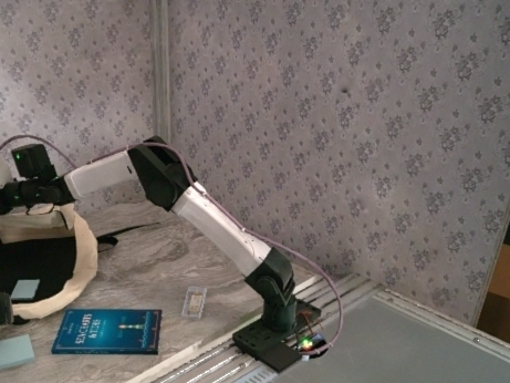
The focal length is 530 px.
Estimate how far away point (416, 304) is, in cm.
116.0
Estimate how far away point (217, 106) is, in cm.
146.2
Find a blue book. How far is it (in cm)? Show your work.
Pixel: (111, 329)
Edges: (57, 332), (160, 332)
Apparent size = 160 - 57 = 103 px
Actual size: about 20.5 cm
Depth = focal length * actual size / apparent size = 530 * 20.5 / 103 = 105.5 cm
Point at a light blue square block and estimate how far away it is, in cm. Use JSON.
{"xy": [9, 353], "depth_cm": 100.2}
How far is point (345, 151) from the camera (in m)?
1.191
